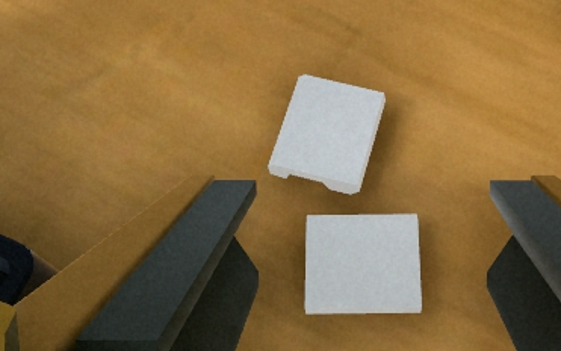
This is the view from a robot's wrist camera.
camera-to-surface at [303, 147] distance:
15.4 centimetres.
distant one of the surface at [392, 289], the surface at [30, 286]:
The surface at [392, 289].
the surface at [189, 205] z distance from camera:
11.7 centimetres.
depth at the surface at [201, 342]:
10.1 centimetres.
